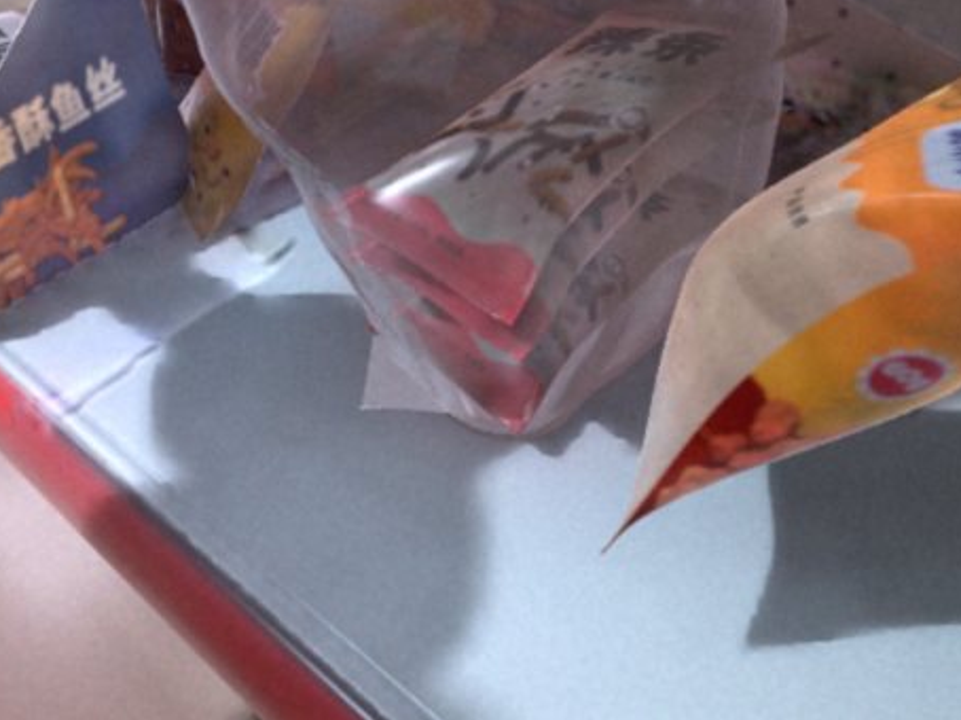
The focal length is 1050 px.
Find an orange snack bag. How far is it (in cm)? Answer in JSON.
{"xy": [788, 367], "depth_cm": 25.8}
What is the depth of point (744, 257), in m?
0.256
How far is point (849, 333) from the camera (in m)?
0.246
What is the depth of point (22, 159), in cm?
50.9
